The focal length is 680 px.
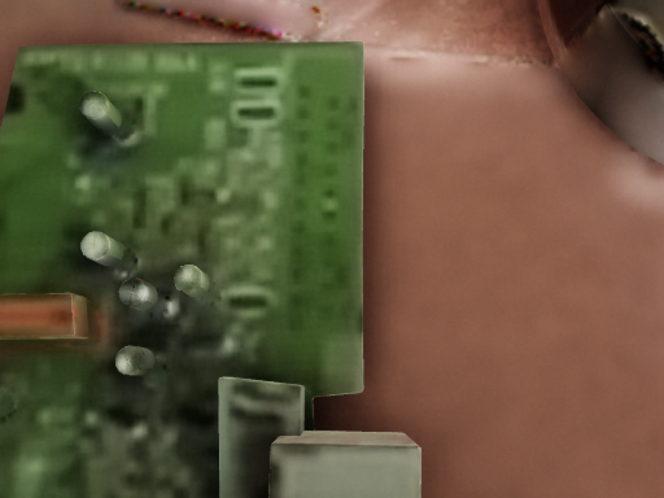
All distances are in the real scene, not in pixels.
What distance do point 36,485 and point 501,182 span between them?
9.0cm

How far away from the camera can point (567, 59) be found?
11.8 cm

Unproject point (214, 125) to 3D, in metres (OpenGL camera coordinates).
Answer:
(-0.020, 0.021, -0.115)

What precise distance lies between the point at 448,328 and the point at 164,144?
57 millimetres

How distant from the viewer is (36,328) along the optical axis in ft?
0.336

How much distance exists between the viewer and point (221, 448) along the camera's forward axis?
96 mm

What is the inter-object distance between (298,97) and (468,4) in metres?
0.038

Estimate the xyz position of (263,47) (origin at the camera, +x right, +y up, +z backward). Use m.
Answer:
(-0.012, 0.035, -0.117)

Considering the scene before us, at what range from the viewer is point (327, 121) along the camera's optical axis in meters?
0.115

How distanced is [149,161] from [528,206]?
2.57 inches

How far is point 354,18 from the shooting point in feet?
0.418

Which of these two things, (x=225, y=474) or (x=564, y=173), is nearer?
(x=225, y=474)

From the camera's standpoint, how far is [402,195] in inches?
4.75

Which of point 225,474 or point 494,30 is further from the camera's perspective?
point 494,30

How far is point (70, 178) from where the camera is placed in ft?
0.371

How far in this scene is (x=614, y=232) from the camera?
0.117 meters

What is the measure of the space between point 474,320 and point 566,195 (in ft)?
0.090

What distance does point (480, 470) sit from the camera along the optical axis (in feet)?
0.367

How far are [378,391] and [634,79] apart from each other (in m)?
0.064

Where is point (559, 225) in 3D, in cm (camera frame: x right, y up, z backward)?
(3.9, 0.4, -11.8)

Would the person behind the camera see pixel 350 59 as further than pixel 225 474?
Yes
